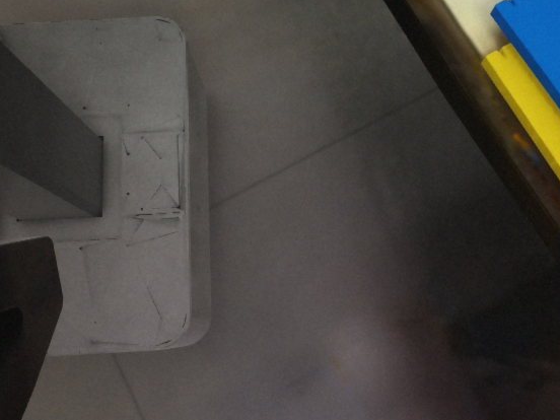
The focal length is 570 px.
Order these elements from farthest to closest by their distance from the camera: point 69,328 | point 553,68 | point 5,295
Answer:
point 69,328 > point 553,68 > point 5,295

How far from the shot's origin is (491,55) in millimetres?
310

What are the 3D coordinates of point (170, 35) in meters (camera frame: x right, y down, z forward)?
(-0.166, -0.267, 0.866)

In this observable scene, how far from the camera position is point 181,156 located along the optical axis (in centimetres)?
82.5

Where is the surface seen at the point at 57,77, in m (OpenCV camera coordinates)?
(-0.334, -0.199, 0.854)

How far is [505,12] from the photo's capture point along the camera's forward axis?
298mm

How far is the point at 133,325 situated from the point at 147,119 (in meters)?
0.298

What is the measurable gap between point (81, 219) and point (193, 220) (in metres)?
0.157

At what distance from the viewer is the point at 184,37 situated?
2.831ft

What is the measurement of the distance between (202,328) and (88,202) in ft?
0.890

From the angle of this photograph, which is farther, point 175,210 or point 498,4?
point 175,210

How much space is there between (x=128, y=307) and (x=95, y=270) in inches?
2.79

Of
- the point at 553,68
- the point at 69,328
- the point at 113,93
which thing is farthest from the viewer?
the point at 113,93

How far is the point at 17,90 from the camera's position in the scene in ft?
1.885

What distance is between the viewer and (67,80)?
0.853m

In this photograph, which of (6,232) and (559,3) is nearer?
(559,3)

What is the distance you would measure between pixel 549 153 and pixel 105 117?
0.685 m

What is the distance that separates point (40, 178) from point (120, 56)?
1.007 ft

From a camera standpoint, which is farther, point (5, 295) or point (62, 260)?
point (62, 260)

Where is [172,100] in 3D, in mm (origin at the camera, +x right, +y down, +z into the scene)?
(-159, -162, 843)

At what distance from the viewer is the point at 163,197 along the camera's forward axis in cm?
81.4

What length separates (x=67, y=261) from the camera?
0.796 metres

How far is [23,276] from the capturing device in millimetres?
90
